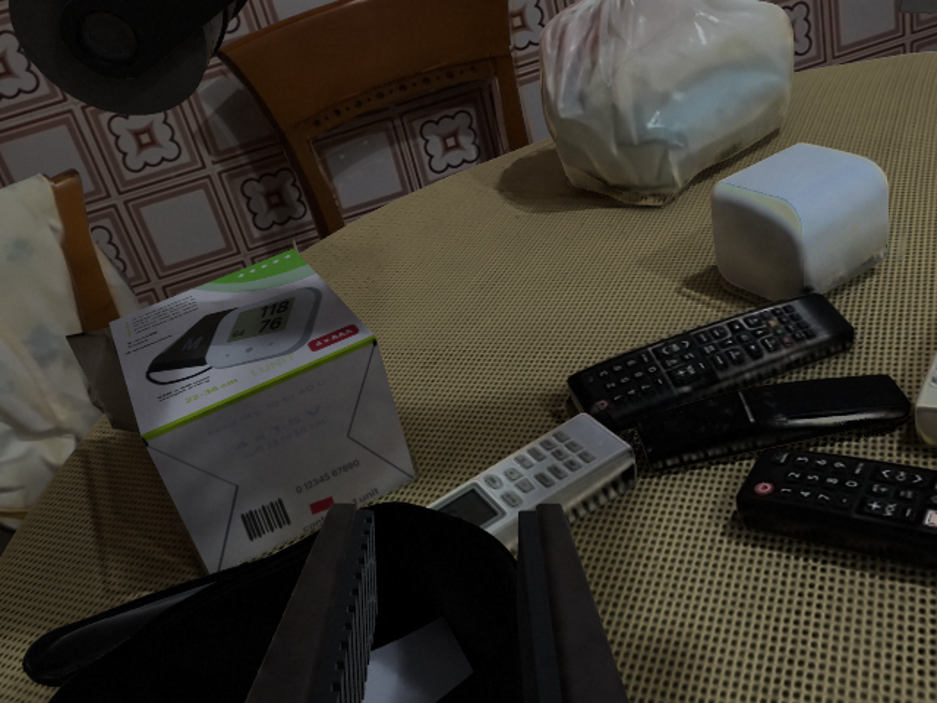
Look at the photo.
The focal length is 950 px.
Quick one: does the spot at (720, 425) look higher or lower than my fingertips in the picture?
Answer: higher
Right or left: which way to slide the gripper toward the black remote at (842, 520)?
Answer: right
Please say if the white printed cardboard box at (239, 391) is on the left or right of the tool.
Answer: left
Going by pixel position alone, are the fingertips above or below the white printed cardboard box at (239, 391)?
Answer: below
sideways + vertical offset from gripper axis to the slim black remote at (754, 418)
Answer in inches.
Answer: right by 6.0 in, down by 4.2 in
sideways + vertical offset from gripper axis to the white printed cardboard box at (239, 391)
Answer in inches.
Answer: left by 4.5 in, down by 3.7 in
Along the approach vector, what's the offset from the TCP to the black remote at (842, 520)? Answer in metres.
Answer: 0.223 m
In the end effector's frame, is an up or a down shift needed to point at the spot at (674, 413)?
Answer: down
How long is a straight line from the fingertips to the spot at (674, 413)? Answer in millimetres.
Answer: 368 mm
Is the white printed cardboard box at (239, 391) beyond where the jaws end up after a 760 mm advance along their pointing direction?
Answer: no
